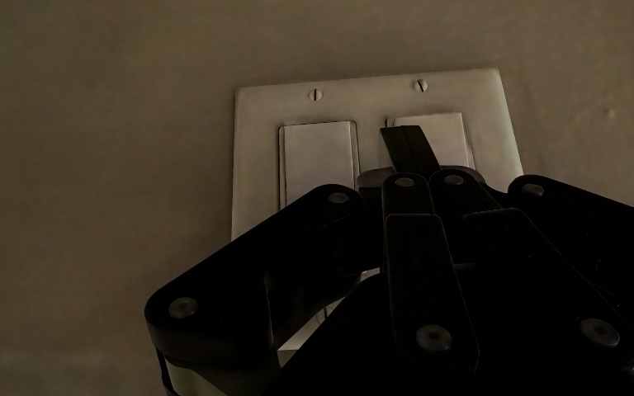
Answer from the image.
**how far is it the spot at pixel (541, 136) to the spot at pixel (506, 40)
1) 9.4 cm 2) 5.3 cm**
2

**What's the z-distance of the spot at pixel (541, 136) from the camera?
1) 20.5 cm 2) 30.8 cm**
1

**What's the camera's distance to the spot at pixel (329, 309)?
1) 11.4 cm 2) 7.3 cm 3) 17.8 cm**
3

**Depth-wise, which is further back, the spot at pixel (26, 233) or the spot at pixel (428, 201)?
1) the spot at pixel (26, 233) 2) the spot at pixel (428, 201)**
1

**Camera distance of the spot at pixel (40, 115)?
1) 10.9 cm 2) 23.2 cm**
2

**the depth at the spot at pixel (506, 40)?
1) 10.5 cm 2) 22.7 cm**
2

